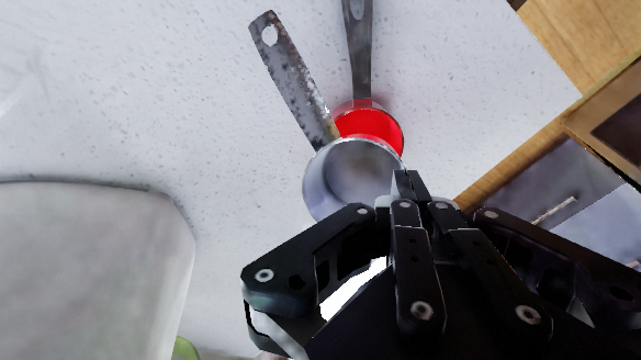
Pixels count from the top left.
Q1. What translation, sideways and vertical only, points the jaws at the measuring cup at column 362, row 114 in mm? Just the number. Count left and up as positive.
A1. (21, 20)

Q2. how far do the fingers have to go forward to get to the measuring cup at column 362, row 114
(in mm) Just the number.
A2. 87

